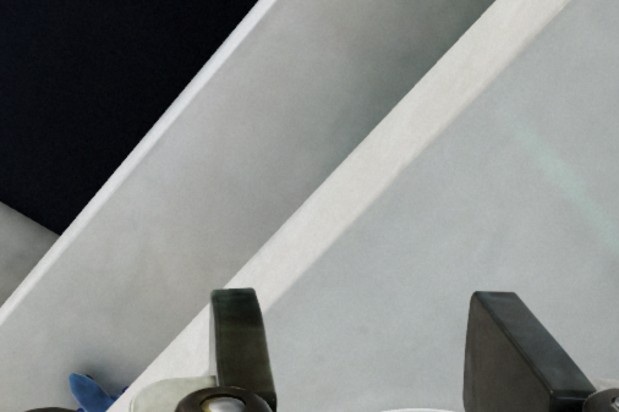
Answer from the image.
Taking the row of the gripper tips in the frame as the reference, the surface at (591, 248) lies above it.
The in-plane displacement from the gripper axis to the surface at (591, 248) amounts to 10.7 centimeters to the right and 4.6 centimeters down.
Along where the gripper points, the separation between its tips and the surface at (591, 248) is 15.7 centimeters.
